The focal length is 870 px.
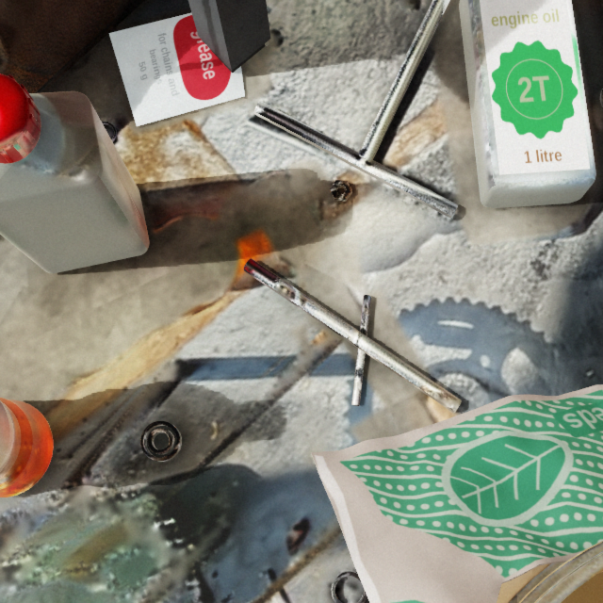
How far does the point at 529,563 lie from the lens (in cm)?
38.2

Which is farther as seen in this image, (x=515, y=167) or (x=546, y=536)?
(x=515, y=167)

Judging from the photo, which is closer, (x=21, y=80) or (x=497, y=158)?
(x=497, y=158)

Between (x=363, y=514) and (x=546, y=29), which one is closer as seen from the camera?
(x=363, y=514)

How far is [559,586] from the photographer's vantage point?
0.345 metres

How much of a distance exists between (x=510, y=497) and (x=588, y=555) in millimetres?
50

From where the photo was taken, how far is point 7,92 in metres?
0.466

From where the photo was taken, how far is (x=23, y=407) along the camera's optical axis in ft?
2.034

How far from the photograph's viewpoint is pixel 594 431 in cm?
42.8

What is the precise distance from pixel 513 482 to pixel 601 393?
74 mm

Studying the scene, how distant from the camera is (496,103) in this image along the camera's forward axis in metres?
0.639

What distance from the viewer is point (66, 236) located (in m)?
0.594

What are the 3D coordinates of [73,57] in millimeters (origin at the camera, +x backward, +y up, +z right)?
(-710, 199, -187)

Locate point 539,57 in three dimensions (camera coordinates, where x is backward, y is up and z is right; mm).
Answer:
(-647, 182, 177)

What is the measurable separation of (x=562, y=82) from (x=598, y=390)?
11.30 inches

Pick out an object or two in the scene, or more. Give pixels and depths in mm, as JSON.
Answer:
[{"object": "white sachet", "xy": [158, 61], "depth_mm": 708}, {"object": "long steel bar", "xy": [347, 333], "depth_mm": 651}, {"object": "ball bearing", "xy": [149, 453], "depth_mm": 637}, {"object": "white oil bottle", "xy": [506, 89], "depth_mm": 642}]

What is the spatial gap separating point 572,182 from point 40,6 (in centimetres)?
40.8

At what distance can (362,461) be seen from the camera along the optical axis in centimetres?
43.0
